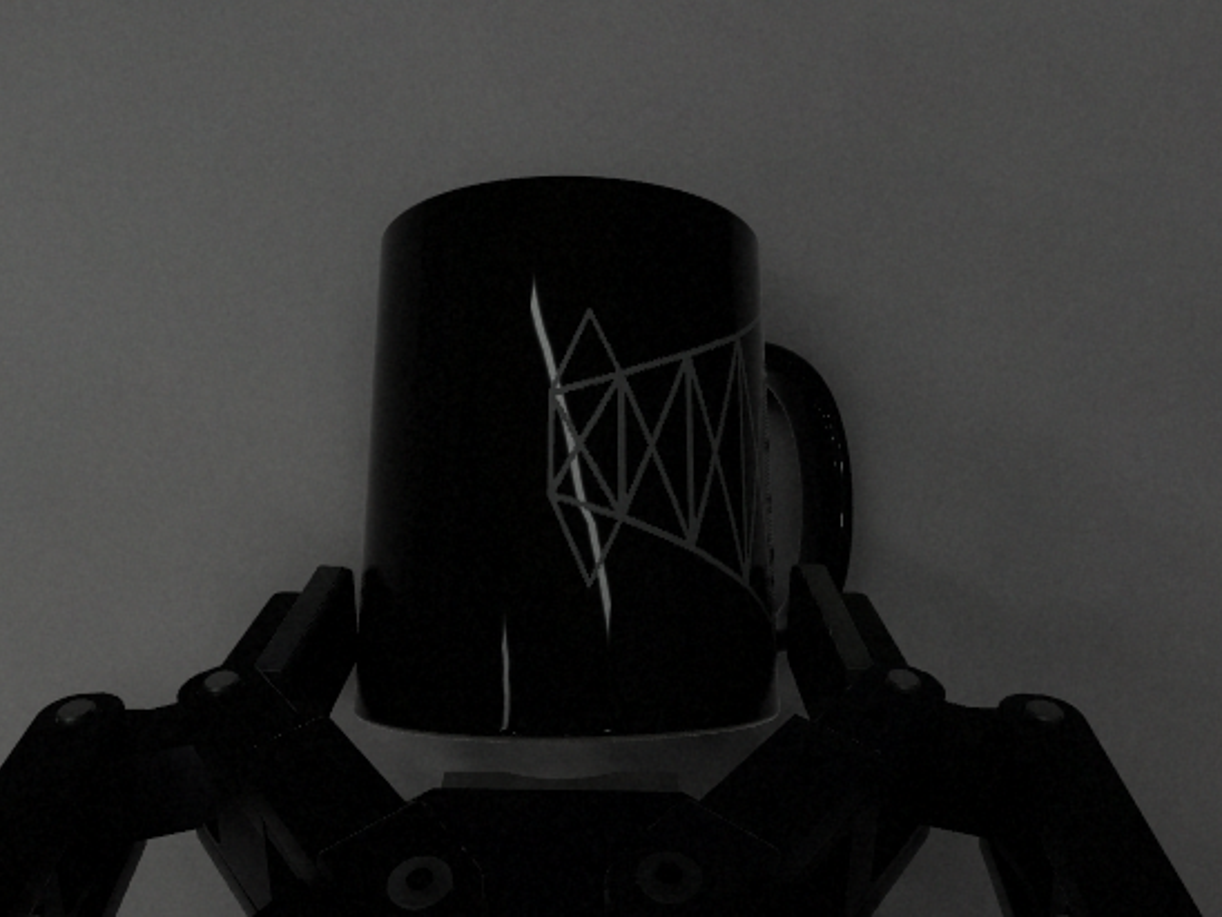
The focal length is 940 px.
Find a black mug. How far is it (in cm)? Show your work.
Position in the image: (531, 516)
Edge pixels: (595, 742), (628, 180)
Size in the image = sqrt((628 - 595)^2 + (742 - 180)^2) = 563 px
Real size: about 9.5 cm
Depth = focal length * real size / size in the image = 940 * 9.5 / 563 = 15.9 cm
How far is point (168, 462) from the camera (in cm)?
22.7
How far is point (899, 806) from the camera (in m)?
0.14
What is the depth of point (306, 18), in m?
0.26
